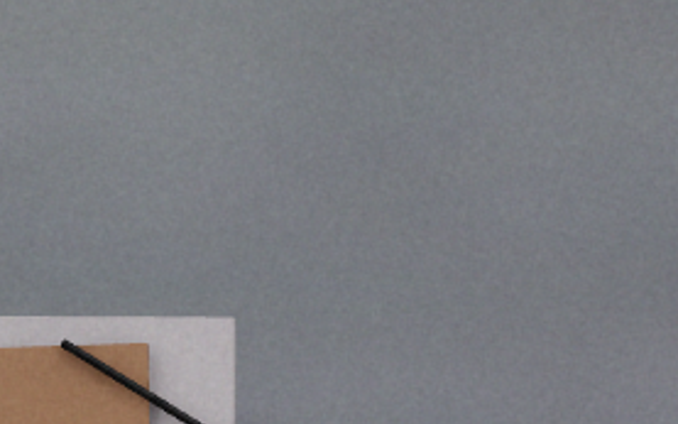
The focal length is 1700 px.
What distance is the spot at pixel (250,101) from the camera at, in feet?
Answer: 10.0 ft
Quick one: depth of the spot at pixel (309,263), in feet?
Answer: 9.0 ft
Is distance camera to the spot at pixel (341,192) smaller than 19 ft?
Answer: Yep
In this image, which is closer: the spot at pixel (86,292) or the spot at pixel (165,368)?
Answer: The spot at pixel (165,368)
